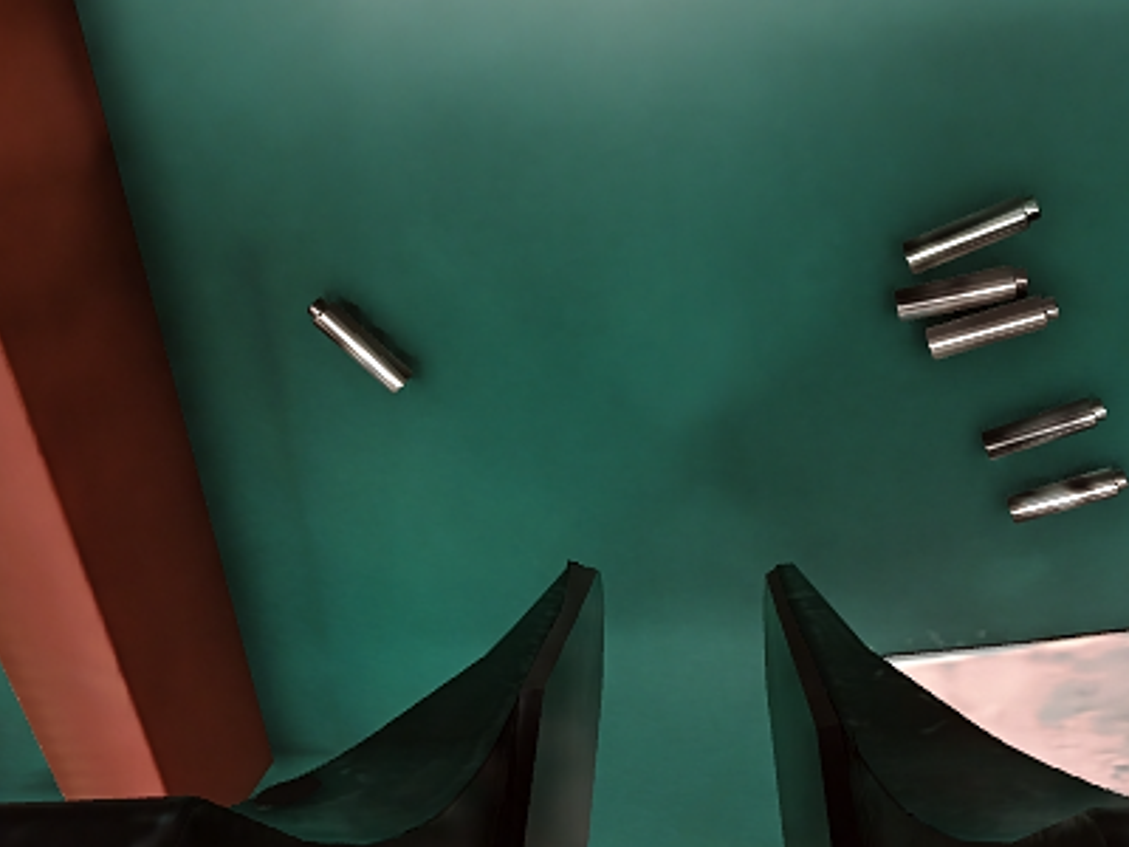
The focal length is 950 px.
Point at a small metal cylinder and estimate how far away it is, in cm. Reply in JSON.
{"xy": [382, 362], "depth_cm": 17.5}
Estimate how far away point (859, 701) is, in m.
0.092
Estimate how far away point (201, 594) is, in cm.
21.1
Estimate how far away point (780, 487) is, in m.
0.187
